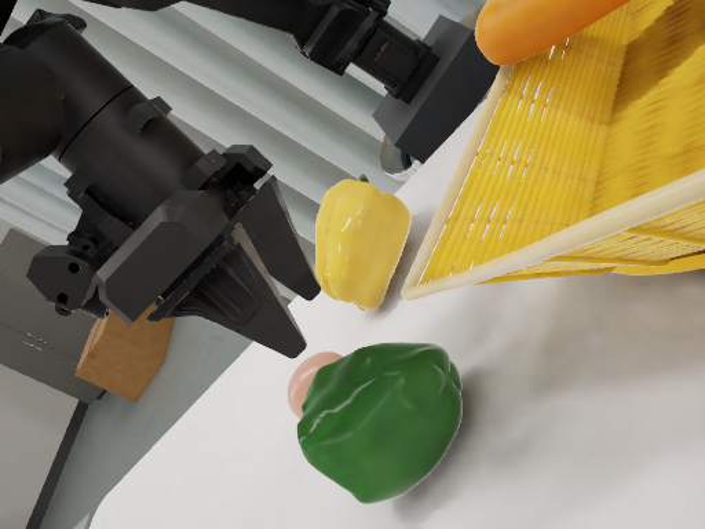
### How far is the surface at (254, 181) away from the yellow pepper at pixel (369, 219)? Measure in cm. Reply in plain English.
As the crow flies, the surface at (254, 181) to the yellow pepper at pixel (369, 219) is 12.1 centimetres.

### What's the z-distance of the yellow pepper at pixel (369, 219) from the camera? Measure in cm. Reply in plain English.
The yellow pepper at pixel (369, 219) sits 63.7 centimetres from the camera.

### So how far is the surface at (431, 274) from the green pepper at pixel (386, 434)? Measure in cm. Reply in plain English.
The distance separating the surface at (431, 274) and the green pepper at pixel (386, 434) is roughly 9.2 centimetres.

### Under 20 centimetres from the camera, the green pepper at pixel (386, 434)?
No.

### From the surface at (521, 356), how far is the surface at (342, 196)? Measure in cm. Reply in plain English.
In the real scene, the surface at (521, 356) and the surface at (342, 196) are separated by 23.5 centimetres, point to point.

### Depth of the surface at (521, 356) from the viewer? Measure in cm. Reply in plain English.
The surface at (521, 356) is at a depth of 46.8 centimetres.

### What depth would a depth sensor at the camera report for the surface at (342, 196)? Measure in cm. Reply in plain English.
The surface at (342, 196) has a depth from the camera of 65.4 centimetres.

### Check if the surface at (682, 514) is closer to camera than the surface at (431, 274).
Yes.

